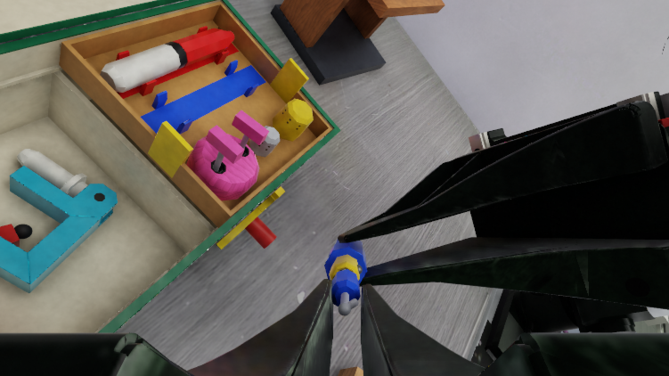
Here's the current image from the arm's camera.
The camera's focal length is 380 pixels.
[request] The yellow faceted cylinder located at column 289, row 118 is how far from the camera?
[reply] Around 31 centimetres.
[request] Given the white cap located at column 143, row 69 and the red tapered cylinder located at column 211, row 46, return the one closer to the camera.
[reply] The white cap is closer to the camera.
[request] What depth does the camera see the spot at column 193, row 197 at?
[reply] It's roughly 25 centimetres from the lens.
